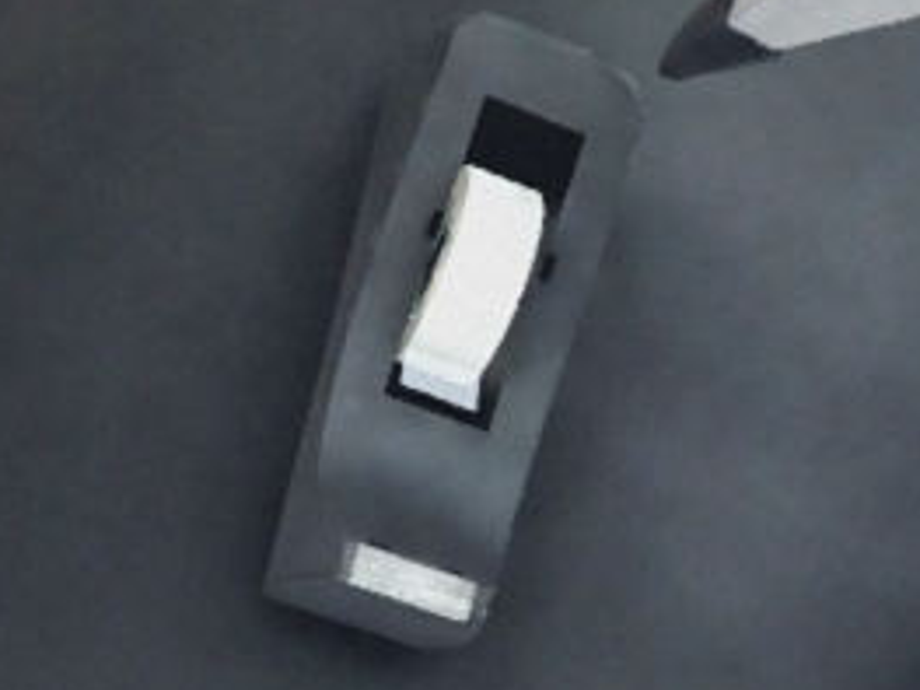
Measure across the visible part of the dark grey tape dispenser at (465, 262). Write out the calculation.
Physical size ≈ 15.1 cm
Opposite edges: (354, 626), (538, 28)
Size in pixels = √((538 - 354)² + (626 - 28)²) = 626 px
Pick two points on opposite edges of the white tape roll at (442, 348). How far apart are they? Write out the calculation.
Physical size ≈ 5.3 cm
Opposite edges: (434, 394), (508, 182)
Size in pixels = √((508 - 434)² + (394 - 182)²) = 225 px
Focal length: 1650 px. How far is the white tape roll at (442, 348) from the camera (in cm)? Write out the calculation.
Distance = focal length · physical size / size in pixels = 1650 · 5.3 / 225 = 38.9 cm
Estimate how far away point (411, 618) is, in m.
0.367
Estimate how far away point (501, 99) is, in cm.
39.6
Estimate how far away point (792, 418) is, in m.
0.464
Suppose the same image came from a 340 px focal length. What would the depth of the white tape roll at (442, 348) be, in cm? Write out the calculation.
Distance = focal length · physical size / size in pixels = 340 · 5.3 / 225 = 8.0 cm
